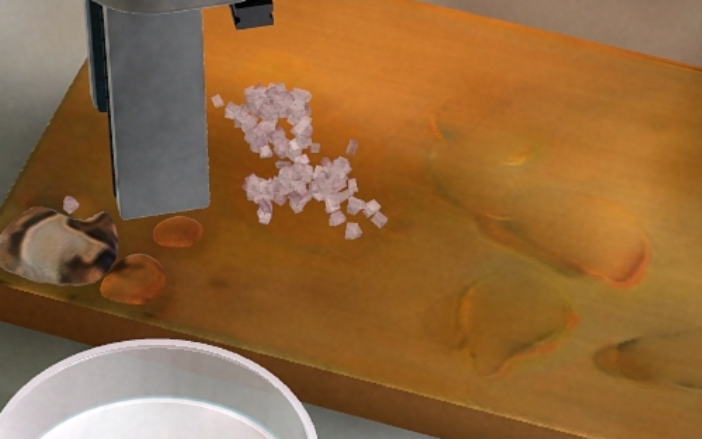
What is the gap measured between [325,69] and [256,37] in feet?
0.072

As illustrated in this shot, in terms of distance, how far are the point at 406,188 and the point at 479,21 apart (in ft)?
0.219

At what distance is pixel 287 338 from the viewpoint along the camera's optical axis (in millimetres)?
791

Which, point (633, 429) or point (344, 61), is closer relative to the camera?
point (633, 429)

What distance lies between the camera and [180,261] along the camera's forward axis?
2.658 ft

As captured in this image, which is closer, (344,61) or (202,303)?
(202,303)

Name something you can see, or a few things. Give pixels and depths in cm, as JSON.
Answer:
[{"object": "food scrap", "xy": [65, 247], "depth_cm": 80.4}]

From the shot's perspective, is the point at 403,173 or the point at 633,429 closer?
the point at 633,429

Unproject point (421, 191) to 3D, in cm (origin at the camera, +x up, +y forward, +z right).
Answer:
(0.7, 82.8, 1.7)

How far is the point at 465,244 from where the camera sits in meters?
0.815

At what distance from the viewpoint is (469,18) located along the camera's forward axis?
2.874 ft

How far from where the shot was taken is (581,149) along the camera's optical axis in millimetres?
840

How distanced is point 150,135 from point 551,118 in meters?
0.173

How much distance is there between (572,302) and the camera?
80.1 cm

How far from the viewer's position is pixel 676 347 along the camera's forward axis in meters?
0.790

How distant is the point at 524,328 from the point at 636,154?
6.8 cm

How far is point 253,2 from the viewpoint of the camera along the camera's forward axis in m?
0.608

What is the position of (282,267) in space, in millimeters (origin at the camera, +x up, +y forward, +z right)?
(-12, 809, -16)
